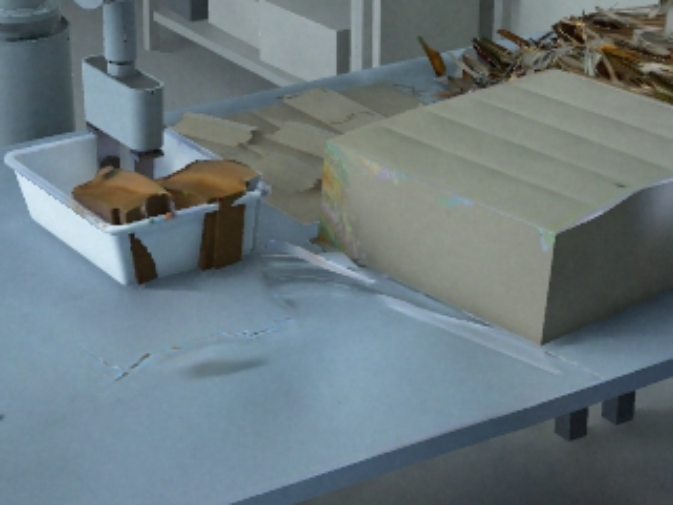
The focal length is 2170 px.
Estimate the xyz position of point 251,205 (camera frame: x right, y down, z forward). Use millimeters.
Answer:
(-107, -59, 2723)

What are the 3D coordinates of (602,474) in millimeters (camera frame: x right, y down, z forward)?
(459, 383, 3742)

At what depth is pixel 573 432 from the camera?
3846 mm

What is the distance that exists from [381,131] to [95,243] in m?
0.39

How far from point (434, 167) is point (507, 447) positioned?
1265 millimetres

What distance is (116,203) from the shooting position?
2642 mm

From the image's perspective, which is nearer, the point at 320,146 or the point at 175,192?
the point at 175,192

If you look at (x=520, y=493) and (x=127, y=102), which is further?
(x=520, y=493)

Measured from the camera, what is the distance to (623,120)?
2.80m

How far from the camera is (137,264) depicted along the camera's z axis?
2.65 meters

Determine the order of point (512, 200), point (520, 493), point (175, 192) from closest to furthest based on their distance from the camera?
point (512, 200), point (175, 192), point (520, 493)

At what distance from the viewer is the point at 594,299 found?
256.5 cm

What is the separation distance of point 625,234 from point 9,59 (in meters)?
1.06

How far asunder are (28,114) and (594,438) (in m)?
1.23

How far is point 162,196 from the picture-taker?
8.753 feet

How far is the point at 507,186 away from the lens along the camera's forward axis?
8.521 ft

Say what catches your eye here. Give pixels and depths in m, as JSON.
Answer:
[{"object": "cardboard blank", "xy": [223, 131], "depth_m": 3.132}, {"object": "white plastic tray", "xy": [171, 249], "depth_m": 2.680}]

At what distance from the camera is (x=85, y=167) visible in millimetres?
2892
